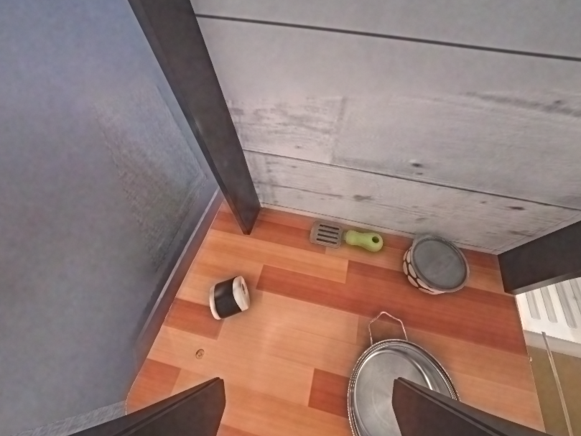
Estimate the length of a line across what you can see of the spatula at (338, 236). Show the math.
Real size ~ 9.2 cm
Edge pixels: (311, 231), (382, 246)
Apparent size = sqrt((382 - 311)**2 + (246 - 231)**2) = 73 px
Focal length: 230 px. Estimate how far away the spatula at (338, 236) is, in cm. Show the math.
Distance = focal length * real size / apparent size = 230 * 9.2 / 73 = 29.0 cm
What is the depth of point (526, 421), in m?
0.214
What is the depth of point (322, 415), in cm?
21.5
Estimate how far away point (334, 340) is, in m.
0.246
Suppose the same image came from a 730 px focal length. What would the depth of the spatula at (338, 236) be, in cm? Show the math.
Distance = focal length * real size / apparent size = 730 * 9.2 / 73 = 92.0 cm
